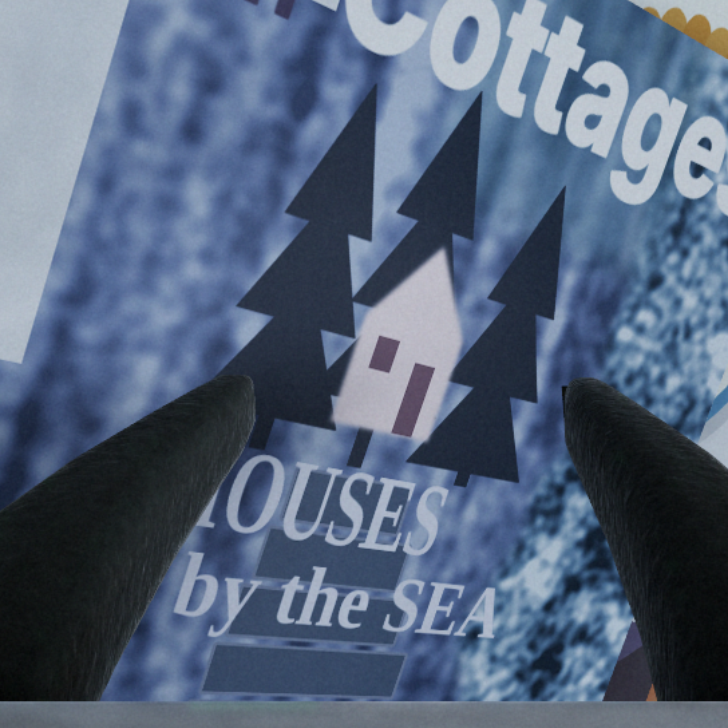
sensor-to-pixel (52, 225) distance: 0.188 metres
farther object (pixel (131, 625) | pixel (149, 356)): pixel (149, 356)
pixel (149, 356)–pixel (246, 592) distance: 0.064 metres
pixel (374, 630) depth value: 0.253 metres
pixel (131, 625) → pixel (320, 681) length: 0.152 metres
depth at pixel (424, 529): 0.250 metres
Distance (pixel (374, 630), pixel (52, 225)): 0.131 metres
